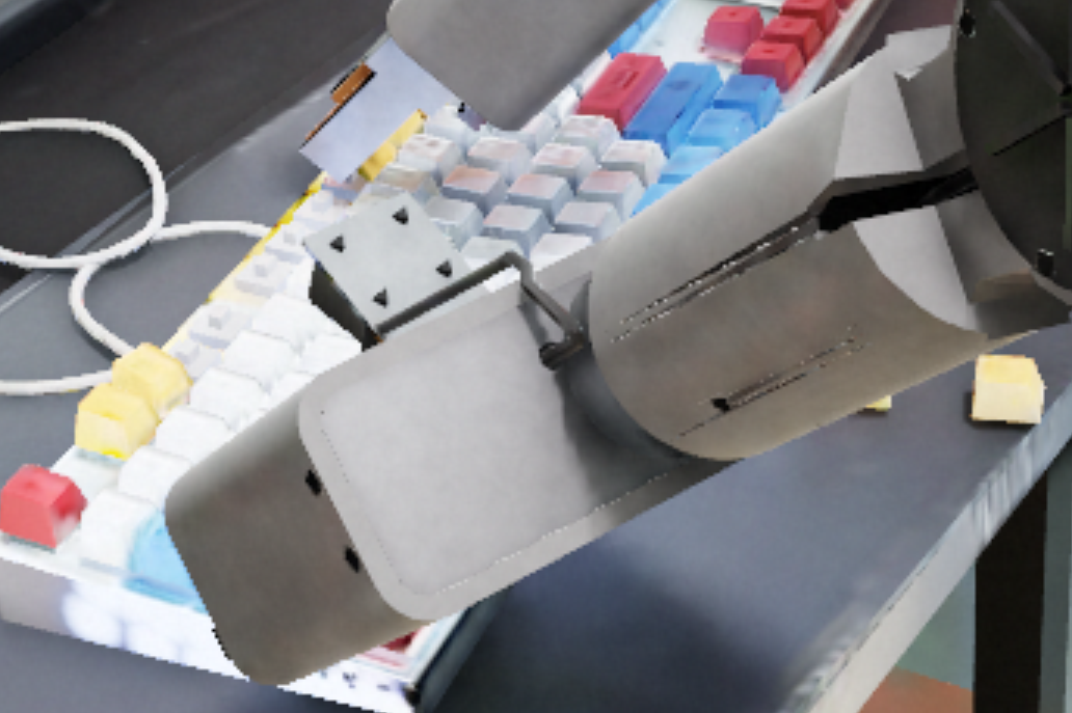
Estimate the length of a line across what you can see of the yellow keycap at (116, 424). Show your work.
Real size ≈ 1.7 cm
Endpoints: (109, 453), (126, 389)
Size in the image = √((126 - 109)² + (453 - 389)²) = 66 px
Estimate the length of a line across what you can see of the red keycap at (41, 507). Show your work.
Real size ≈ 1.8 cm
Endpoints: (32, 541), (53, 470)
Size in the image = √((53 - 32)² + (541 - 470)²) = 74 px
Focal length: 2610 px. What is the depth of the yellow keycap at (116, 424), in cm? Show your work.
Depth = focal length · real size / size in the image = 2610 · 1.7 / 66 = 67.2 cm
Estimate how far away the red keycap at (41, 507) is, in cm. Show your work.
Depth = focal length · real size / size in the image = 2610 · 1.8 / 74 = 63.5 cm
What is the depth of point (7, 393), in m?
0.73
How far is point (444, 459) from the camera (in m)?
0.45
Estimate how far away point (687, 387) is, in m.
0.42
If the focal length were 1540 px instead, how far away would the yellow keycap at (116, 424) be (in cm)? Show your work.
Depth = focal length · real size / size in the image = 1540 · 1.7 / 66 = 39.7 cm
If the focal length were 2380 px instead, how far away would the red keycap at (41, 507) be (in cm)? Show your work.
Depth = focal length · real size / size in the image = 2380 · 1.8 / 74 = 57.9 cm
